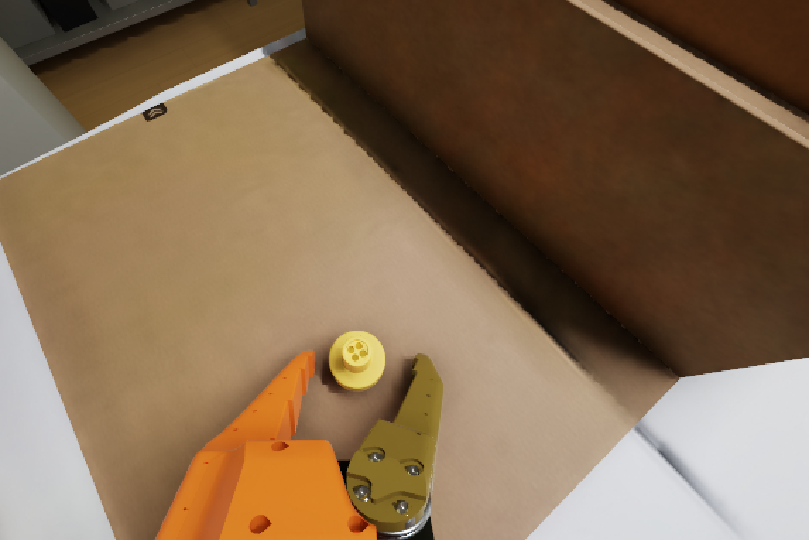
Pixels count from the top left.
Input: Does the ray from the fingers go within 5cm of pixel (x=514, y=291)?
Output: Nope
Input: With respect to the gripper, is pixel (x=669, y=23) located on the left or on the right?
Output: right
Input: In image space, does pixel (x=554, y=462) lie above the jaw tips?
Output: Nope
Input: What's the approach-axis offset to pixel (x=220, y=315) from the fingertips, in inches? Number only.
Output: 0.6
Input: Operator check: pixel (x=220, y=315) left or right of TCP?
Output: left
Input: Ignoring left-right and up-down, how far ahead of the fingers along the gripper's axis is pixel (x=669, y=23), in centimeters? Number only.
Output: 16.9
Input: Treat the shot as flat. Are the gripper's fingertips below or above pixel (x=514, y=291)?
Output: Below
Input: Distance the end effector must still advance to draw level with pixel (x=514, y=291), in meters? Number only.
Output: 0.024
